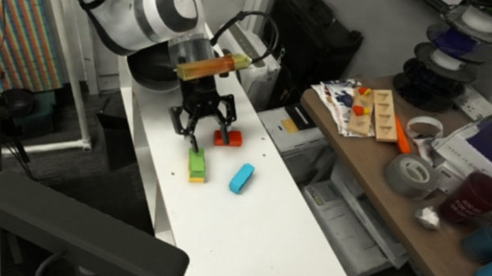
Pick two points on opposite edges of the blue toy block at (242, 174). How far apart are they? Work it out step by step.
Real size: about 7.0 cm
Opposite edges: (231, 190), (250, 165)
Size in pixels = sqrt((250 - 231)^2 + (190 - 165)^2) = 31 px
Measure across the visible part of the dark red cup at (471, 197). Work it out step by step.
Real size: about 9.2 cm
Opposite edges: (466, 178), (476, 216)
Size in pixels = sqrt((476 - 466)^2 + (216 - 178)^2) = 39 px
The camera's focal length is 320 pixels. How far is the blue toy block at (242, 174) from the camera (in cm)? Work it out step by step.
Distance from the camera = focal length * real size / size in pixels = 320 * 7.0 / 31 = 72.3 cm
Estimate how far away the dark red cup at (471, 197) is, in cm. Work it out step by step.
Distance from the camera = focal length * real size / size in pixels = 320 * 9.2 / 39 = 75.5 cm
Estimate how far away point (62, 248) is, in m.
0.240
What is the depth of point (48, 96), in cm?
162.4
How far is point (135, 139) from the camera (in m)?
1.049
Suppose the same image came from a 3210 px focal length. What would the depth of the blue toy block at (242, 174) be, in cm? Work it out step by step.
Distance from the camera = focal length * real size / size in pixels = 3210 * 7.0 / 31 = 724.8 cm
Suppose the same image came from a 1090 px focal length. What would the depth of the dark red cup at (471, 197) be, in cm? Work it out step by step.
Distance from the camera = focal length * real size / size in pixels = 1090 * 9.2 / 39 = 257.1 cm
